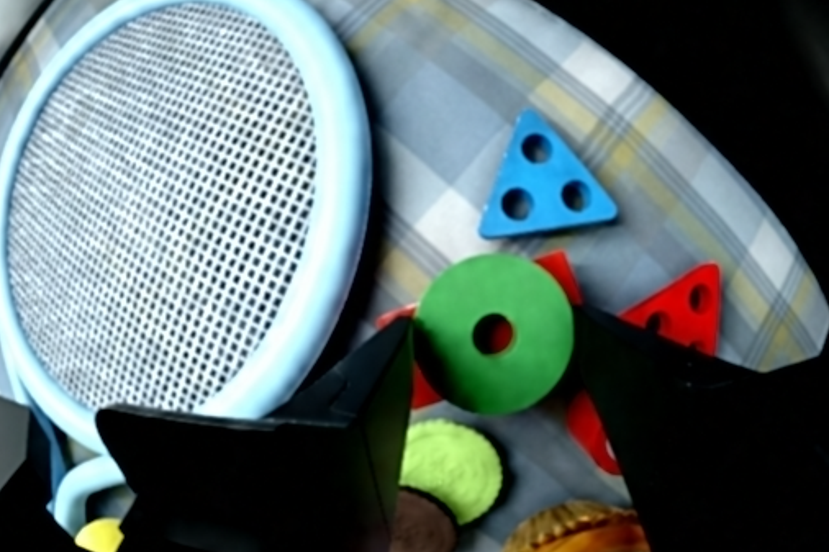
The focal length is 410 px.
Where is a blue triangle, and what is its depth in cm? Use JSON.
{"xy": [598, 203], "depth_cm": 14.1}
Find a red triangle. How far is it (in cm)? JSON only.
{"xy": [680, 325], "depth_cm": 13.6}
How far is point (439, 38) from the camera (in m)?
0.156
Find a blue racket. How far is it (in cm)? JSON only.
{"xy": [348, 141], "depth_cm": 13.3}
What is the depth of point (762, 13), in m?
0.364
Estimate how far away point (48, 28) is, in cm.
15.9
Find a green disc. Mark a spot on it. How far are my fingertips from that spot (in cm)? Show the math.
Where the fingertips would meet: at (487, 328), depth ≈ 11.0 cm
Green disc: at (551, 320), depth ≈ 10.7 cm
Ahead = object depth - fingertip depth = 10.7 - 11.0 = -0.3 cm
Right of the fingertips ≈ 1.7 cm
Down from the fingertips ≈ -0.2 cm
Total distance = √(ahead² + right² + down²) = √((-0.3)² + 1.7² + (-0.2)²) = 1.7 cm
